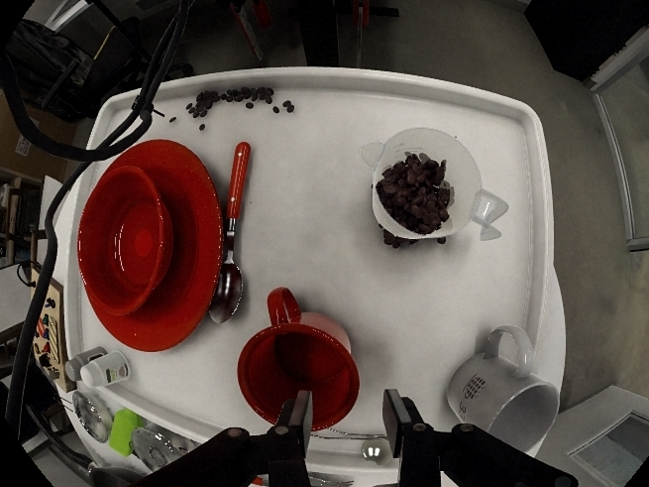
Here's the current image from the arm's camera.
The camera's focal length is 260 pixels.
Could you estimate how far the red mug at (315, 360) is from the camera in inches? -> about 9.7 inches
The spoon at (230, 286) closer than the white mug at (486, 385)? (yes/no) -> no
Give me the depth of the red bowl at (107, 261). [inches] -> about 10.4 inches
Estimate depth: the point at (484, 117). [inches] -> about 9.9 inches
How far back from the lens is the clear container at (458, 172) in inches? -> about 7.6 inches
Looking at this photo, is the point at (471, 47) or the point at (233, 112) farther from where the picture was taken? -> the point at (471, 47)
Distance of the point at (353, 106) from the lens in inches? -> about 10.5 inches
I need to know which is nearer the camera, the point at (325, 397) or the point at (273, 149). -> the point at (325, 397)
